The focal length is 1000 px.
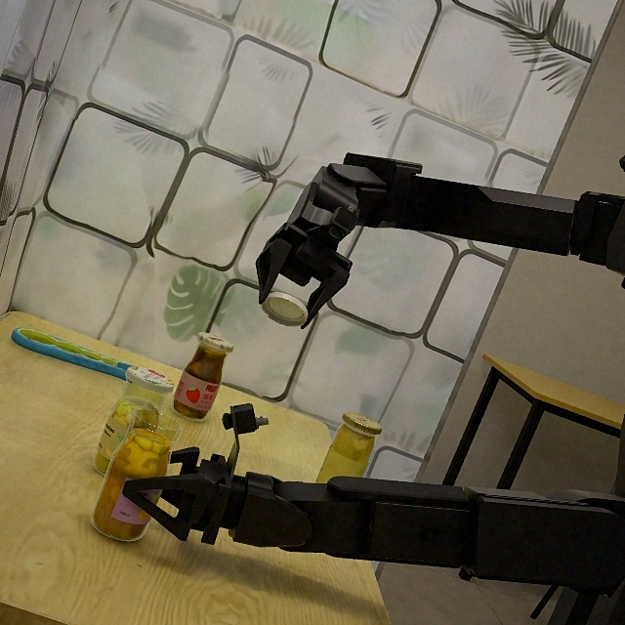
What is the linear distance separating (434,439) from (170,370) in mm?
545

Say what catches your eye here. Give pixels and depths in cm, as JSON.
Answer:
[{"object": "orange jar", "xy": [107, 510], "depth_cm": 100.7}]

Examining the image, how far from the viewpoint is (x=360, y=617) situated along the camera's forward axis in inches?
41.84

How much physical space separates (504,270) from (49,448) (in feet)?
3.37

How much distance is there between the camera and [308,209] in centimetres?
126.3

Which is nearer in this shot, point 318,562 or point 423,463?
point 318,562

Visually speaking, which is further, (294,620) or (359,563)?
(359,563)

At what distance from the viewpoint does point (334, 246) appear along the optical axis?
4.087 ft

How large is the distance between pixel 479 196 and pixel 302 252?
41.5 centimetres

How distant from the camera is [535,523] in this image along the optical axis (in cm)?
101.9

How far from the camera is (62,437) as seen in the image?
1.24m

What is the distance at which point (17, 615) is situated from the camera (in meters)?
0.82

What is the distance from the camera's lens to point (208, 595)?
97.4 cm

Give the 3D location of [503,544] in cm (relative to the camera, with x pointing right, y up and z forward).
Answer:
(19.5, -23.6, 101.7)

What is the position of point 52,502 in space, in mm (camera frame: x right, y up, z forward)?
(-272, -199, 1043)

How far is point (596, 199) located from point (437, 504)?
0.62 metres

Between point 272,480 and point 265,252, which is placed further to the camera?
point 265,252

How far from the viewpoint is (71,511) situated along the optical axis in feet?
3.41
